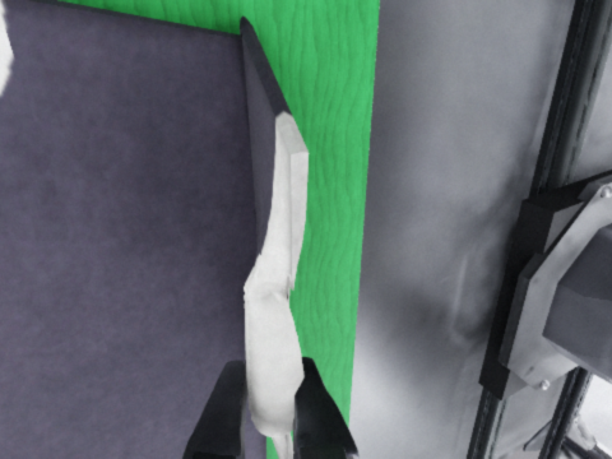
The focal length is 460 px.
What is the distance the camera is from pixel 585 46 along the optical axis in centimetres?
32.6

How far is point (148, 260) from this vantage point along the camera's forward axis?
144 mm

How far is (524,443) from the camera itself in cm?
64.2

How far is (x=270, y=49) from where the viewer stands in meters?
0.14

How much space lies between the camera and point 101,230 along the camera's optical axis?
5.23 inches

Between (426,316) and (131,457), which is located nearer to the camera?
(131,457)

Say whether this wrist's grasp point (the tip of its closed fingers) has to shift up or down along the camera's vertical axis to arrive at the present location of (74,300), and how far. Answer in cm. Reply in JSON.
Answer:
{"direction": "up", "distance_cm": 1.9}

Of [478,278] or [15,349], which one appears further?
[478,278]

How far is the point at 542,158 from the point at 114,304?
1.133ft

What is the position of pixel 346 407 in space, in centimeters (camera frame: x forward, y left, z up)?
(24.9, -2.1, -9.5)

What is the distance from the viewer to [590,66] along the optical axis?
0.33m

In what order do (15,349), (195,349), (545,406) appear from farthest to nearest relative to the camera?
(545,406) → (195,349) → (15,349)

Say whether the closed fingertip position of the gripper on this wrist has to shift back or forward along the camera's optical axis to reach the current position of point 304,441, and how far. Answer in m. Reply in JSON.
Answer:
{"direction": "back", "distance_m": 0.029}

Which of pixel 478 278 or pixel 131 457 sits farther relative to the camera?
pixel 478 278

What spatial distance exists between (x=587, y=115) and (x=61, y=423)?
0.38 metres

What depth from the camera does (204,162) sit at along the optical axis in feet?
0.46

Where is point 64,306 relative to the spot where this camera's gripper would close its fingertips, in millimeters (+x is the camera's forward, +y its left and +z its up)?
(8, 64, 17)

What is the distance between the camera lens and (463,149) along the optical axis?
32.7 centimetres

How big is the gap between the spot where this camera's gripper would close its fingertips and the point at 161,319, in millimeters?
49

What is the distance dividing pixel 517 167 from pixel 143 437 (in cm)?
32.5

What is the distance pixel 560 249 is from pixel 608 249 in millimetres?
41

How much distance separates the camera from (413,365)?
1.340 feet

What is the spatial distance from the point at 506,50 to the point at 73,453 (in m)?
0.33

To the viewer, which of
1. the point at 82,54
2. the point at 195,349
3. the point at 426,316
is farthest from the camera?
the point at 426,316

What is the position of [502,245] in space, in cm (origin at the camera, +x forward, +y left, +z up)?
(40.6, -16.7, -1.4)

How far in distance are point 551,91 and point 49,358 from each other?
0.37m

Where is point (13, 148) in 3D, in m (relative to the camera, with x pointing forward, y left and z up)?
(0.113, 0.074, 0.021)
